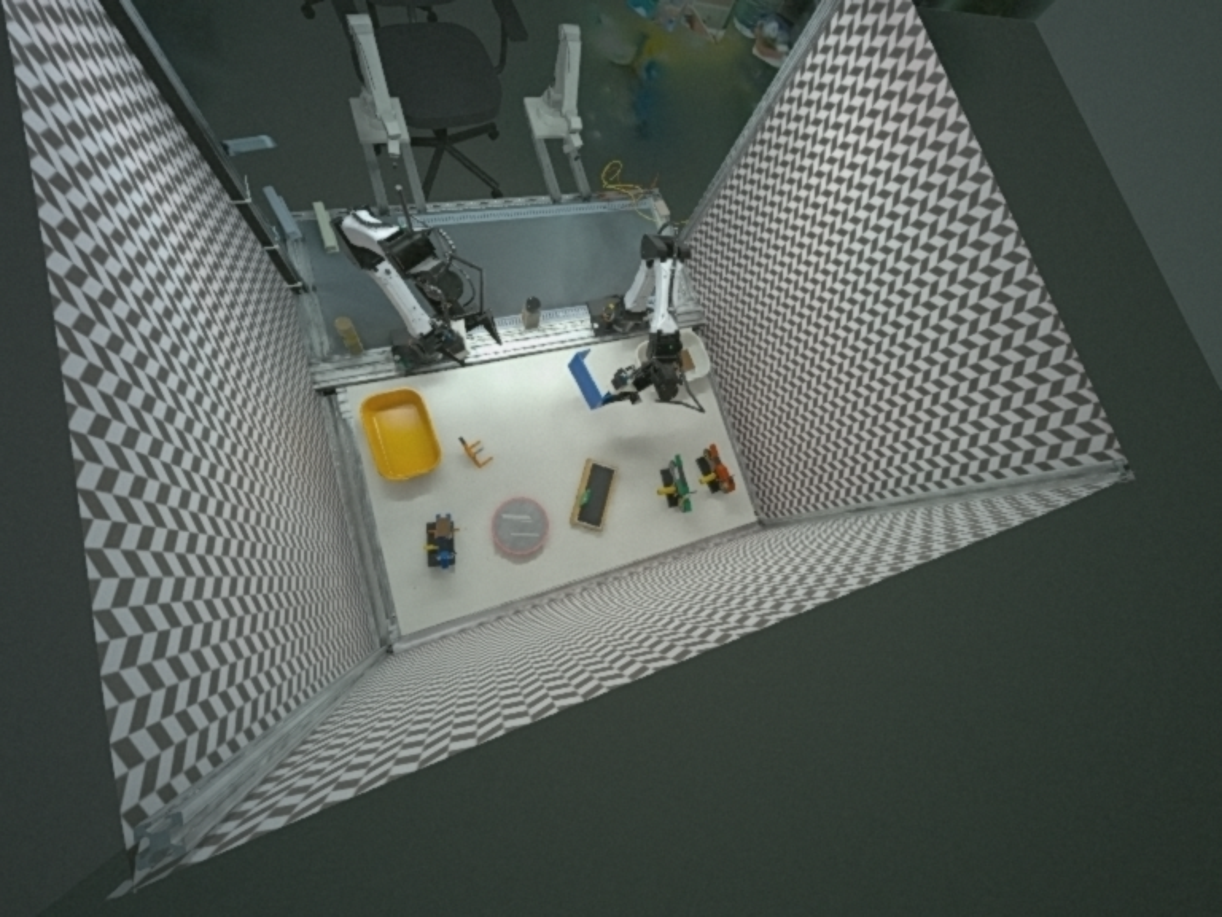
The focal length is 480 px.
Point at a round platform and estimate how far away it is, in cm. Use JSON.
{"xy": [511, 521], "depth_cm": 135.9}
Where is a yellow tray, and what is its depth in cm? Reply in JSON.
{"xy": [401, 425], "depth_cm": 135.9}
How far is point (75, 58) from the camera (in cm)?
56.2
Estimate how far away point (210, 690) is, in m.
0.50
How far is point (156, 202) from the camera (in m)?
0.67
